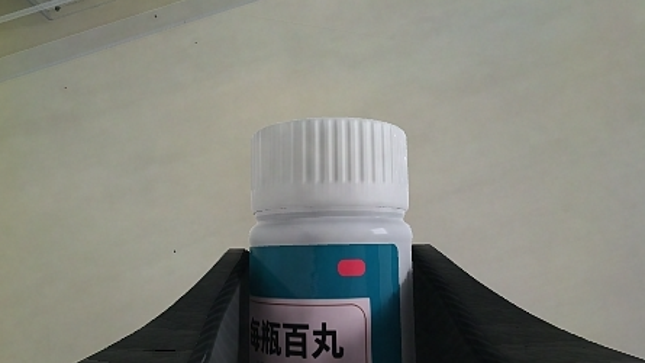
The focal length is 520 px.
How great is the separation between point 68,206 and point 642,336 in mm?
309

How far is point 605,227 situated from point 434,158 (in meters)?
0.098

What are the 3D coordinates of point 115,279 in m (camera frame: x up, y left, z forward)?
(-0.051, 0.108, 0.272)

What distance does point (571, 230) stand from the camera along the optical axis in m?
0.279

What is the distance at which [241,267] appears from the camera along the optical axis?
108 millimetres

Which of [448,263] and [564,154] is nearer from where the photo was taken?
[448,263]

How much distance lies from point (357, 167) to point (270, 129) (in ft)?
0.065

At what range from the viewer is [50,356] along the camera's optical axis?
265 mm

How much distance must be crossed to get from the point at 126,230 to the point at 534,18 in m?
0.255

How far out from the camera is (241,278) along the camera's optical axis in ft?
0.344

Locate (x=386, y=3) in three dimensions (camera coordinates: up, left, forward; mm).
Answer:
(102, -37, 299)

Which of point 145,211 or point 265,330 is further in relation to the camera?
point 145,211

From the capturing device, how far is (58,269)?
10.71 inches

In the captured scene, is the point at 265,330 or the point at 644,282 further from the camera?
the point at 644,282

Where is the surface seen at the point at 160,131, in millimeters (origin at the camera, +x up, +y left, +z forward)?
(27, 89, 285)

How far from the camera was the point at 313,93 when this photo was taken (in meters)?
0.290

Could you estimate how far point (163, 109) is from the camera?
28.7cm

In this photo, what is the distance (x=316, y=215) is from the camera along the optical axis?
102 mm

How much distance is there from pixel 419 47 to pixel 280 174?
0.702 ft

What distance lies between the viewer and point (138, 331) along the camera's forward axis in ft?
0.263

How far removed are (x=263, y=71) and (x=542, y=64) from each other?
0.158 m
